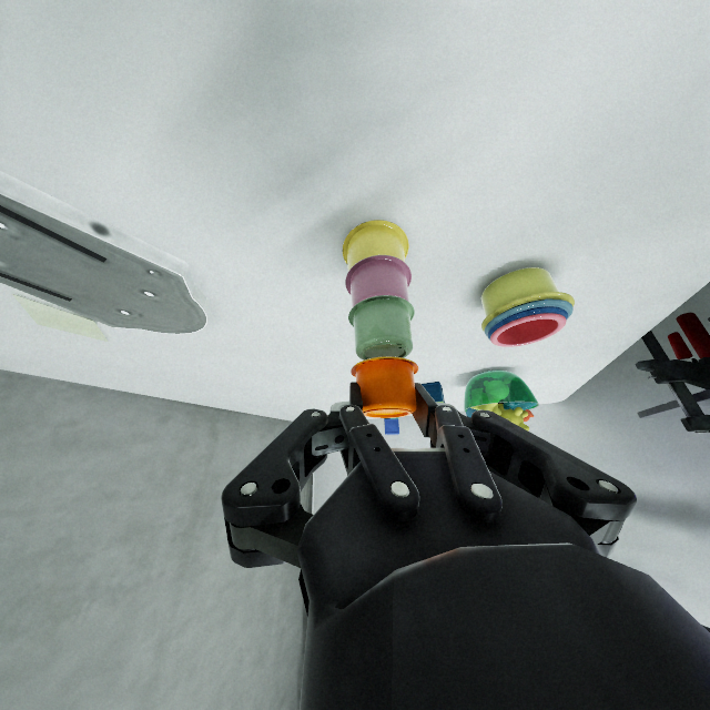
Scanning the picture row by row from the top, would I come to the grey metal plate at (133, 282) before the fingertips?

yes

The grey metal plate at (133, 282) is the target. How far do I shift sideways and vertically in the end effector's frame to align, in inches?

left: 9.9 inches / up: 3.2 inches

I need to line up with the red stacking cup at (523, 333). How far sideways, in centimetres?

right: 18.8 centimetres

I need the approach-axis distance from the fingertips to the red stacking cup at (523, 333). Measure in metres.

0.110 metres

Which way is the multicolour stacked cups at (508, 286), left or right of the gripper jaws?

right

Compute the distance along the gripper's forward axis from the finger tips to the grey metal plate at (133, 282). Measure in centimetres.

10.5 centimetres

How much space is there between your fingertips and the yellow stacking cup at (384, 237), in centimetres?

13.1 centimetres

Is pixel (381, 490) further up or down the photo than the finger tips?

down

